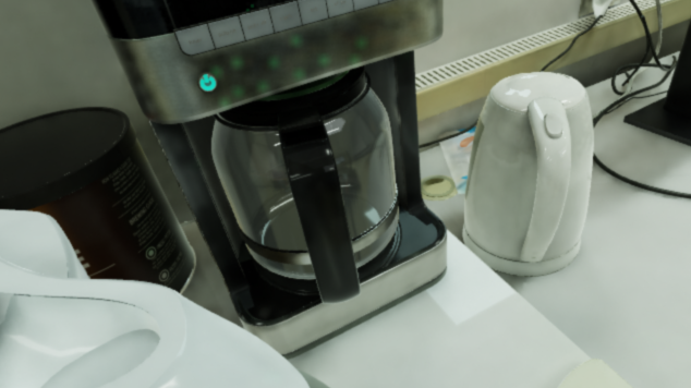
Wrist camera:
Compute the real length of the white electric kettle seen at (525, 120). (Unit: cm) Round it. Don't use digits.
twenty-three centimetres
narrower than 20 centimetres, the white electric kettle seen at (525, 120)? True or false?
true
